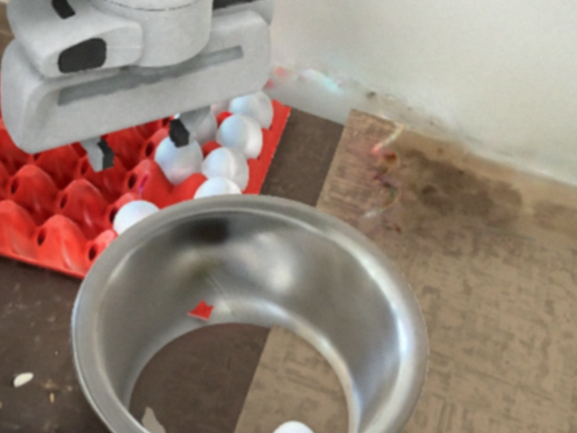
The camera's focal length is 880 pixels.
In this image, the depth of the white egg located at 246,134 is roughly 32.9 inches.
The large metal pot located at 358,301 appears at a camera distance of 27.4 inches.
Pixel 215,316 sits 30.1 inches from the camera.
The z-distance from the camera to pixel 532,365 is 30.9 inches.
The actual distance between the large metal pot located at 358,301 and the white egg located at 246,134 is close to 8.8 inches.
